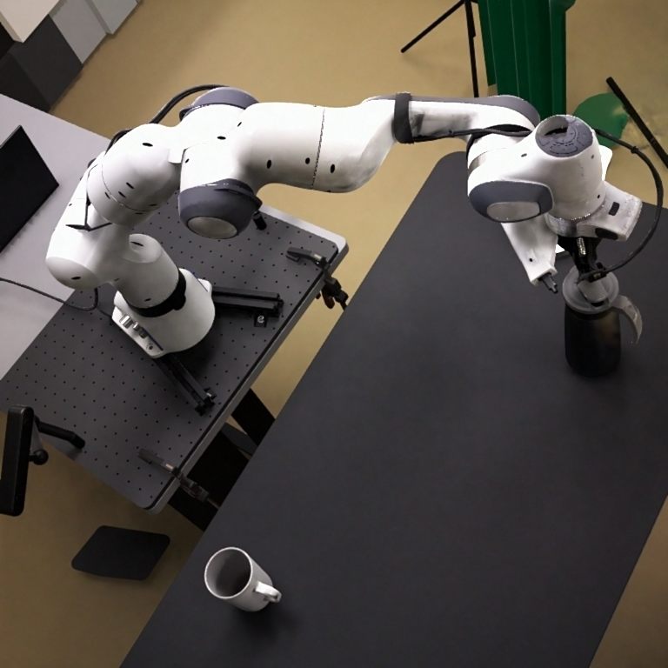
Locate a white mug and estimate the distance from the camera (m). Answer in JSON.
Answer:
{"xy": [230, 575], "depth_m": 1.553}

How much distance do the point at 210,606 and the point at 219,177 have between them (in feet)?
2.601

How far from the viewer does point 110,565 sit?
8.020 ft

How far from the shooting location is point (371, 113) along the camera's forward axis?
3.888 feet

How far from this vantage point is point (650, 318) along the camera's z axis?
162.5 centimetres

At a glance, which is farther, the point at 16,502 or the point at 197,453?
the point at 197,453

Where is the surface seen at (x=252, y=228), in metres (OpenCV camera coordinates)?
(-0.173, -0.225, 1.907)

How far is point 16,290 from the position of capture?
202.2cm

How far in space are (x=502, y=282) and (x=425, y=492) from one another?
448 mm

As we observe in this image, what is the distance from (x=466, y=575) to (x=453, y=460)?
0.672ft

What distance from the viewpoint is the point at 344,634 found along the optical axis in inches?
58.79

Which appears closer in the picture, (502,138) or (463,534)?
(502,138)

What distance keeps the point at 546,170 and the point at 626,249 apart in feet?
2.071

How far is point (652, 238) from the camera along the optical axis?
1.703 metres

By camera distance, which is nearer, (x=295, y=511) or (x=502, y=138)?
(x=502, y=138)

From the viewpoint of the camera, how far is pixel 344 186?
1184mm

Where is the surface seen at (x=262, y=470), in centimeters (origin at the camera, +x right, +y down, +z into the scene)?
(-13.5, 25.6, 168.3)

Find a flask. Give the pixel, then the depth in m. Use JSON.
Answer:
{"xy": [595, 354], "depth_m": 1.520}

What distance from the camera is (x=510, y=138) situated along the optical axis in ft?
3.934
